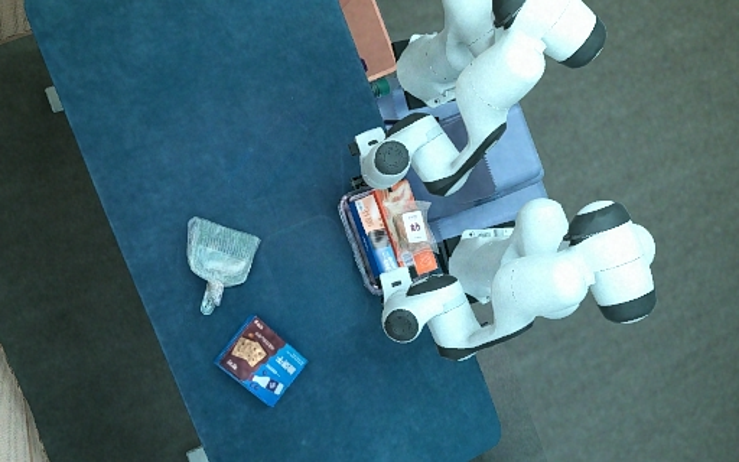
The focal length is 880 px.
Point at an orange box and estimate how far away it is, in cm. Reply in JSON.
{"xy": [397, 195], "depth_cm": 205.6}
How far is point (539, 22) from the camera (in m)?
1.504
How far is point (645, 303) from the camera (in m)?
1.505
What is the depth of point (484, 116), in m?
1.615
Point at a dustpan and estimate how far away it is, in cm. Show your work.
Position in the image: (215, 250)
Opposite edges: (187, 261), (245, 280)
Apparent size = √((245 - 187)² + (280 - 261)²) = 61 px
Real size ≈ 13.3 cm
Distance = focal length · real size / apparent size = 880 · 13.3 / 61 = 191.9 cm
